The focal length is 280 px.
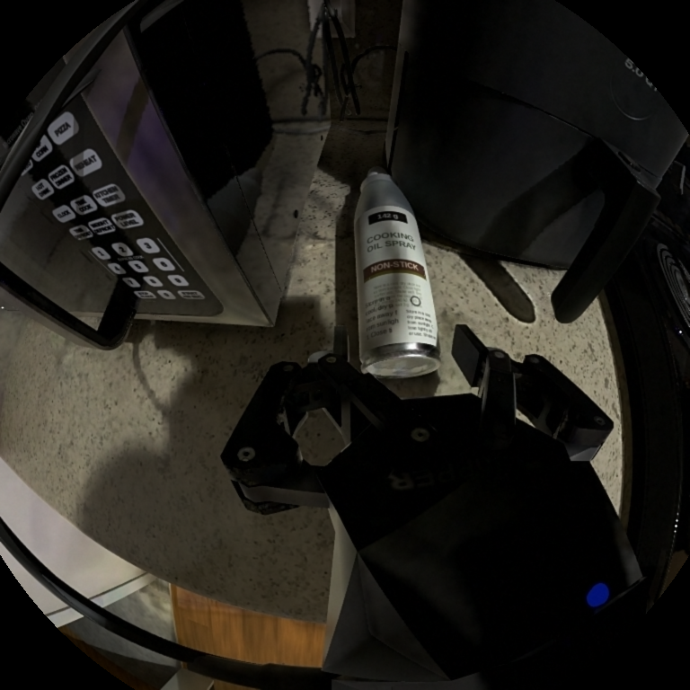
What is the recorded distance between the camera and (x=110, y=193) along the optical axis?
65 mm

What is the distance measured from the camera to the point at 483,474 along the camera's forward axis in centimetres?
4.0

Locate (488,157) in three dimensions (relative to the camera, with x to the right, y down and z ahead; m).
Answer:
(0.096, -0.125, 0.139)

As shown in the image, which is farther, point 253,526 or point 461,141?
point 253,526

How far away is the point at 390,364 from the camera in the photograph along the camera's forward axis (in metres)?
0.186

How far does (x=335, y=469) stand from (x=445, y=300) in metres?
0.185

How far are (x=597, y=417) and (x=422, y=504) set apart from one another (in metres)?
0.079

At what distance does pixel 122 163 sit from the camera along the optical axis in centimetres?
5.4

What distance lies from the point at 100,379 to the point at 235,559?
21.1 cm

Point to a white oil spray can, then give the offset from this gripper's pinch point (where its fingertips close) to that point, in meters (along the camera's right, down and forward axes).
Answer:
(411, 340), offset (0.003, 0.004, -0.018)

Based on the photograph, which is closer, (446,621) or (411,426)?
(446,621)

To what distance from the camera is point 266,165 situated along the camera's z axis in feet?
0.432

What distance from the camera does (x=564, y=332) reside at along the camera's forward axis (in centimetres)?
20.8

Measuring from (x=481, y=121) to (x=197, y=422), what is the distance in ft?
0.952

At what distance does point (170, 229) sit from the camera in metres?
0.087

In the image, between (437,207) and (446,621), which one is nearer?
(446,621)

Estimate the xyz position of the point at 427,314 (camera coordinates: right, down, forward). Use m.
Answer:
(0.050, -0.019, 0.163)

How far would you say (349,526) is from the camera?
2.21 inches
